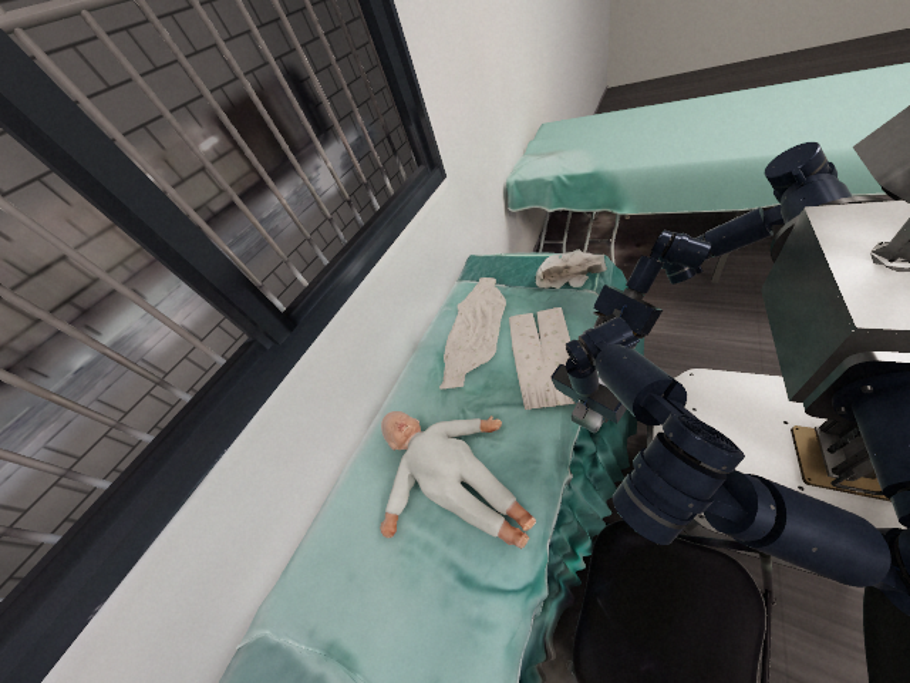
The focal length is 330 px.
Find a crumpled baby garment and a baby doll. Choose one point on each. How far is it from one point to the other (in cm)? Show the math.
Crumpled baby garment: at (560, 269), depth ≈ 123.6 cm
Baby doll: at (437, 447), depth ≈ 88.1 cm
Difference in the image plane ≈ 71.3 cm
Depth difference = 123.6 − 88.1 = 35.5 cm
Straight-line distance = √(difference in the image plane² + depth difference²) = √(71.3² + 35.5²) = 79.6 cm
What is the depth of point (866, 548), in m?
0.352
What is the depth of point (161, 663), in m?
0.686
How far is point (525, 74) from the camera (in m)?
1.868
